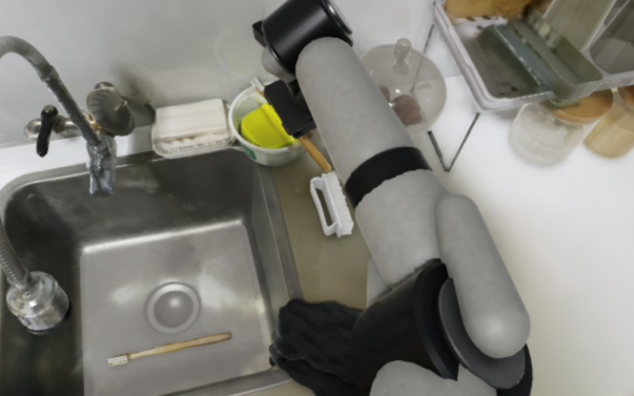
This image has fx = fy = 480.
Which of these two is further from the camera: the flexible neck tap spout @ <42, 297>, the wooden toothbrush @ <321, 161>?
the wooden toothbrush

Guess how far point <283, 176> is from the lens.
716 millimetres

is the camera less than 1000 millimetres away from the dark grey-green tray @ <571, 73>
Answer yes or no.
yes

